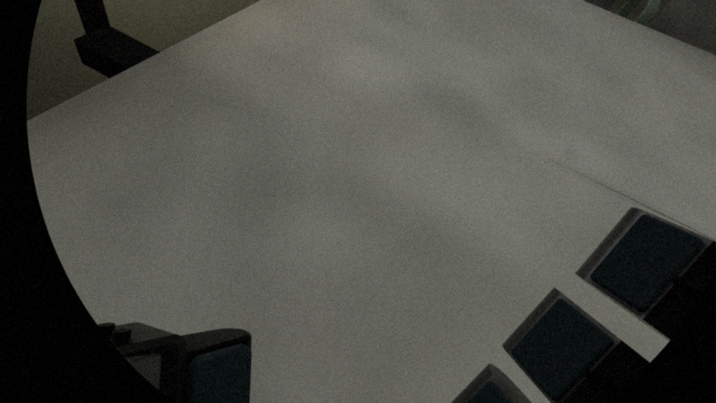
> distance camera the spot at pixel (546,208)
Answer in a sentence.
I'd estimate 450 mm.
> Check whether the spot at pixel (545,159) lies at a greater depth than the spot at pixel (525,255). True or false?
true
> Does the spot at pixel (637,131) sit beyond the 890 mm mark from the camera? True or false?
false
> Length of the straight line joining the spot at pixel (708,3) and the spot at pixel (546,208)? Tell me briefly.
Around 926 mm, point to point.
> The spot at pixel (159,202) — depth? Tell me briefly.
Close to 352 mm.
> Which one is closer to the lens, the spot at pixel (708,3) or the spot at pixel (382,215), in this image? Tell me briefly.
Closer: the spot at pixel (382,215)
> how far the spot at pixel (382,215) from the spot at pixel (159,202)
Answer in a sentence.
That's roughly 203 mm.
